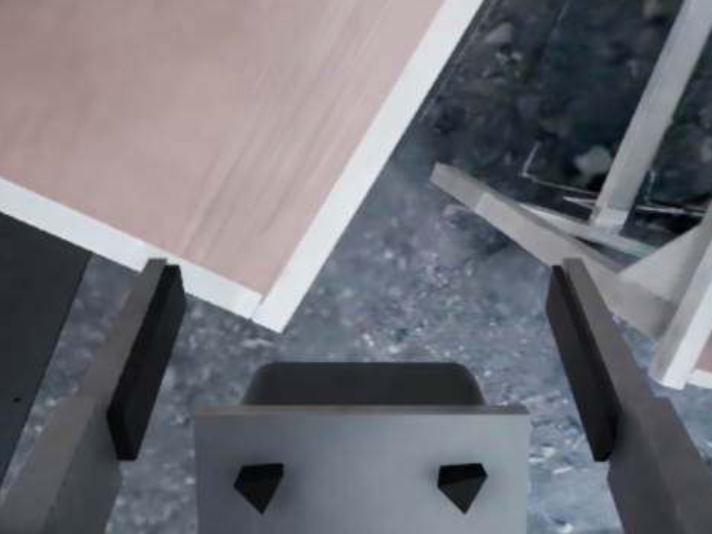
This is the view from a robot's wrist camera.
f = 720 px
Q1. Estimate depth: point (29, 502). Measure in centimeters.
A1. approx. 10.5 centimetres

Q2. Estimate depth: point (13, 275). Measure in centimeters.
A2. approx. 77.8 centimetres

Q3. Estimate depth: point (140, 382). Measure in centimeters.
A3. approx. 13.4 centimetres

